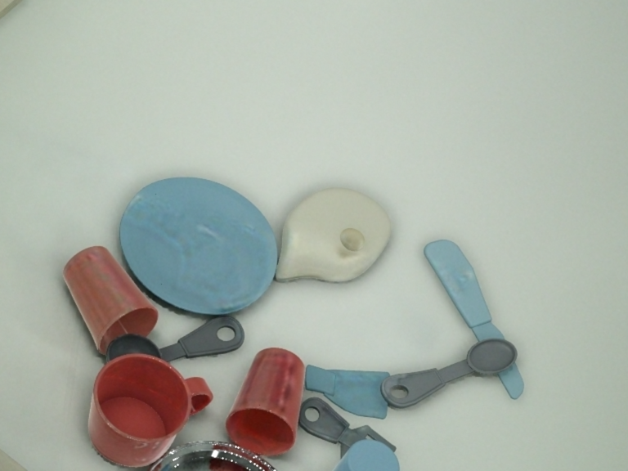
Prompt: How far do you reckon the red cup at <135, 396> is from the blue plate at <210, 263>?
(1) 0.4 feet
(2) 0.2 feet
(3) 0.1 feet
Response: (1)

Prompt: For this image, determine the depth of the grey toy spoon at <500, 357>.
(1) 10.6 feet
(2) 6.6 feet
Response: (2)

Prompt: If I drew a straight line from the grey utensil at <201, 343> to the blue utensil at <361, 392>, how long would it be?
(1) 0.3 feet
(2) 0.5 feet
(3) 0.2 feet
(4) 0.1 feet
Response: (1)

Prompt: Any idea how far the grey toy spoon at <500, 357> is from the red tumbler at <272, 413>?
(1) 0.3 feet
(2) 0.6 feet
Response: (2)

